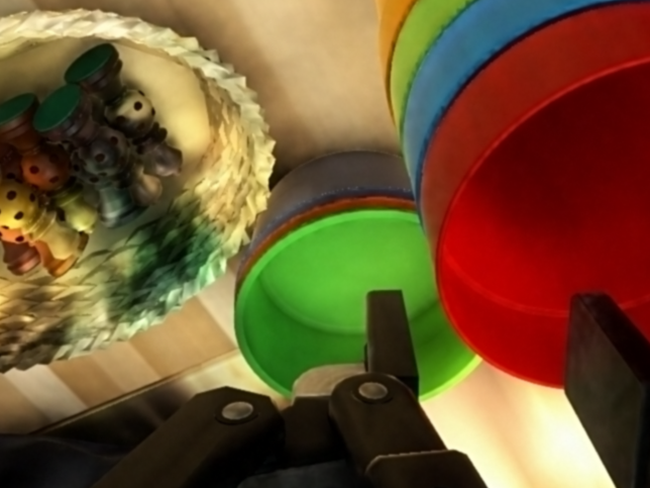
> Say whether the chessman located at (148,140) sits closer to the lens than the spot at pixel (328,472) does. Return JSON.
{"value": false}
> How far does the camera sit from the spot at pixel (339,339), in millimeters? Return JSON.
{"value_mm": 474}
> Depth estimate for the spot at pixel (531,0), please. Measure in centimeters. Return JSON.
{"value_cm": 18.1}
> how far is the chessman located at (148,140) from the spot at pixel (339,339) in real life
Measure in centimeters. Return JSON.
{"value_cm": 15.7}
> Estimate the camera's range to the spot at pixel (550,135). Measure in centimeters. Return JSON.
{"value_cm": 27.4}
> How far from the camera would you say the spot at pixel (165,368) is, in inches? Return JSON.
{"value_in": 20.3}
